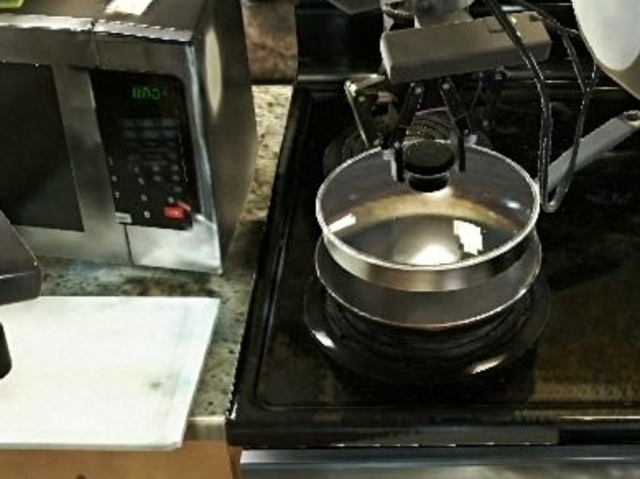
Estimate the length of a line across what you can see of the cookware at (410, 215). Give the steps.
True span ≈ 19.9 cm
Endpoints: (317, 215), (537, 215)
Apparent span = 537 − 317 = 220 px
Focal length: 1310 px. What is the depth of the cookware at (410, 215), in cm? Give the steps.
Distance from the camera = focal length × true span / apparent span = 1310 × 19.9 / 220 = 118.5 cm
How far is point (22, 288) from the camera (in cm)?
80.0
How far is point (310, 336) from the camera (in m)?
1.222
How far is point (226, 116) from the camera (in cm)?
136.3
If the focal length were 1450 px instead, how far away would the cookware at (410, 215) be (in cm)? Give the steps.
Distance from the camera = focal length × true span / apparent span = 1450 × 19.9 / 220 = 131.2 cm
